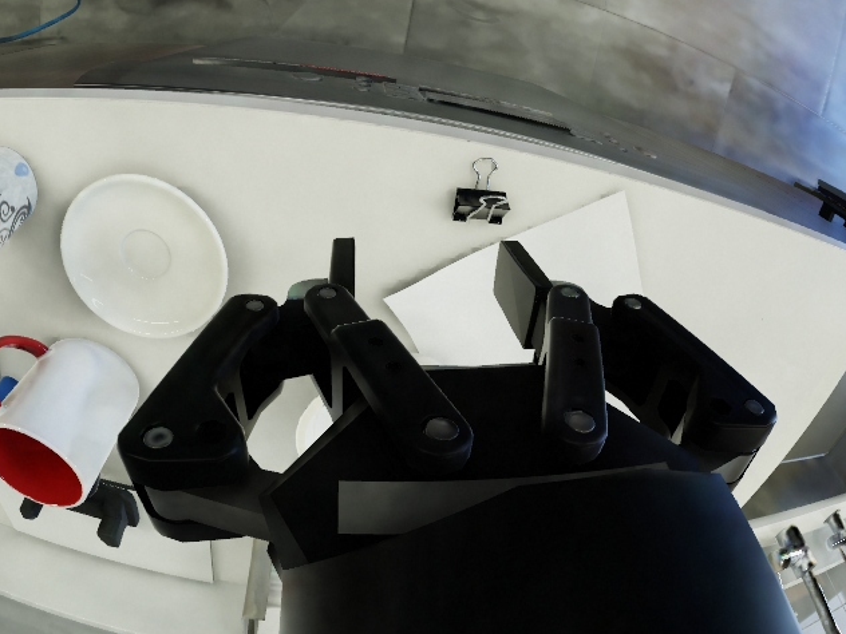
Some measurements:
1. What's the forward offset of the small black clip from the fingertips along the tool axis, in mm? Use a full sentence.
The axial distance from the jaws to the small black clip is 116 mm.
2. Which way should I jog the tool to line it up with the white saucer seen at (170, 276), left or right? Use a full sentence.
With the gripper as reference, the white saucer sits to the left.
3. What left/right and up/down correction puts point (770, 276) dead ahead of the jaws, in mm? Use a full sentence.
To line the gripper up with point (770, 276), it should move 346 mm right and 76 mm down.
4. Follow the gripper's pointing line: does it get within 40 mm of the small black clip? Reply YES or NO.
NO.
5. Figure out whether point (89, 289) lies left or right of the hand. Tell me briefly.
To reach point (89, 289), the hand has to go left.
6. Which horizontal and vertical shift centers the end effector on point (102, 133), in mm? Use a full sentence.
The planar move that aligns the end effector with point (102, 133) is 184 mm left and 28 mm up.
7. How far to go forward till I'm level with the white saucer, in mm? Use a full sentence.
Looking down the gripper's axis, the fingertips are behind the white saucer by 126 mm.
